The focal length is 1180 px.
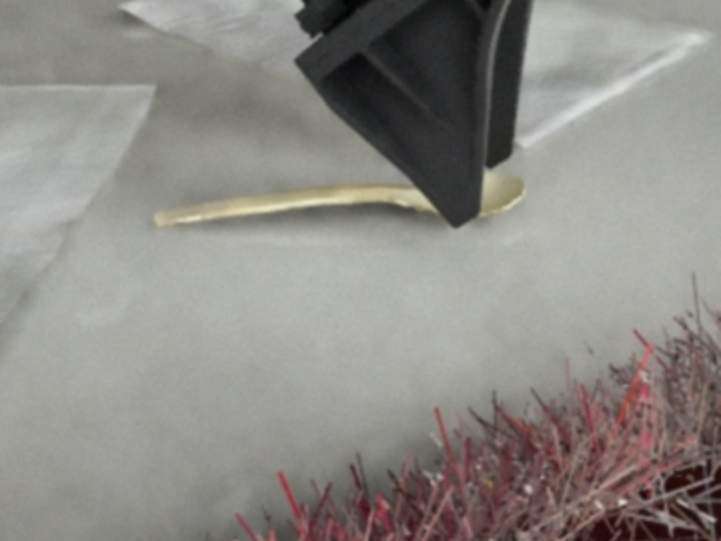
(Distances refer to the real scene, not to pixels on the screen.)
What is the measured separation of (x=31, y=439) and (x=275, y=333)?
0.09m

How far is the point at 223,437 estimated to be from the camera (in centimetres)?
35.1

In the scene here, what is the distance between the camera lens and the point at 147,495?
0.33 m

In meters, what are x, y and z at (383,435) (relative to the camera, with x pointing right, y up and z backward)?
(0.007, -0.049, -0.350)

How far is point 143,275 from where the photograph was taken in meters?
0.43

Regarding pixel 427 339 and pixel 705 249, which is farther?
pixel 705 249

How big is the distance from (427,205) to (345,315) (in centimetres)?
7.6

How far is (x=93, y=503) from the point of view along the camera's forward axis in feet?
1.08

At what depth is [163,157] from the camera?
518 millimetres

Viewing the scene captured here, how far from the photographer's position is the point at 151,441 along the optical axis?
351 millimetres

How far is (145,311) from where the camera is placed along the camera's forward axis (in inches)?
16.21

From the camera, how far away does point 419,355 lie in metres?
0.39

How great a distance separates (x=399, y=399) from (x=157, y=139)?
22.2 centimetres

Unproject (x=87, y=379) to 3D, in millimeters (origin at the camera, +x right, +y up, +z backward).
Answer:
(-86, -35, -378)

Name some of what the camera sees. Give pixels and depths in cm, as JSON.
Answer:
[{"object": "pale yellow spoon", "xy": [271, 201], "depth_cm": 46.1}]

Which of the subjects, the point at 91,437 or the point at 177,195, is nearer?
the point at 91,437

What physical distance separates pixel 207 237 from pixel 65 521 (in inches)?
6.19
